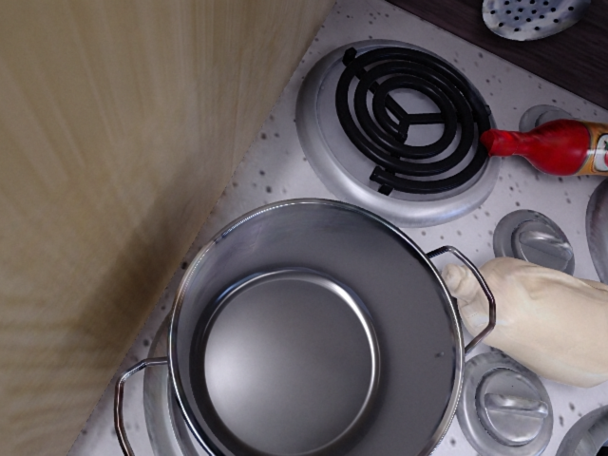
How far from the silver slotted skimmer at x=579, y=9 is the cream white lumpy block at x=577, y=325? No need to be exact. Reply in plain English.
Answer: Around 0.19 m.
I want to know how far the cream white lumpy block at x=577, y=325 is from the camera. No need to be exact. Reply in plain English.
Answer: The cream white lumpy block at x=577, y=325 sits about 0.22 m away.
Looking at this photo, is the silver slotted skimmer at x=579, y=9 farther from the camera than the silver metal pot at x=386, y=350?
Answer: Yes.
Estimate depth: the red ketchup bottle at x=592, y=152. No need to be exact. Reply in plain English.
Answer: 0.27 m from the camera.
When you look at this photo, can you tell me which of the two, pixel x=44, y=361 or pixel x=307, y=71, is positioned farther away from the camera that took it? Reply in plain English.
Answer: That's pixel x=307, y=71.
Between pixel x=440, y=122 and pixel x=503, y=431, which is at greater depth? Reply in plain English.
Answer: Pixel x=440, y=122, it's more distant.
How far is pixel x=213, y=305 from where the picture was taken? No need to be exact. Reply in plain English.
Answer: 0.20 m, roughly.
